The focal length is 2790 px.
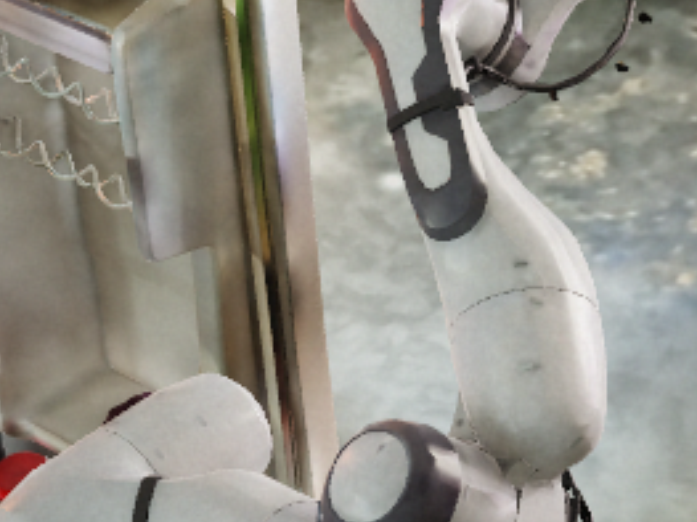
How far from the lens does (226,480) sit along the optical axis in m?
2.085

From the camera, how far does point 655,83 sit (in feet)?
12.684

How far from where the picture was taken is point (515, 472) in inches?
76.86

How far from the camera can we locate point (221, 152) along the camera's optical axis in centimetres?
247.9

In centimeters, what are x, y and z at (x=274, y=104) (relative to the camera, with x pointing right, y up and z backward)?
(-6.5, 13.7, -243.9)

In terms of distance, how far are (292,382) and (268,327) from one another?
0.080m

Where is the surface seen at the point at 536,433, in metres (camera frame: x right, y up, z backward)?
(0.130, -0.119, -1.933)

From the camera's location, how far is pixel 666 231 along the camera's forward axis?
3611 mm

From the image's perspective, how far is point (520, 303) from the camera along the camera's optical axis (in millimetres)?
1961

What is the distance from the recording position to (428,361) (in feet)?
11.268

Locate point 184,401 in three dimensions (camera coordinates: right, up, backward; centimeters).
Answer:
(-13.0, -11.1, -219.7)

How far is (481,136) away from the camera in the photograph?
2.006m

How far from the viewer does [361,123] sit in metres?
3.827
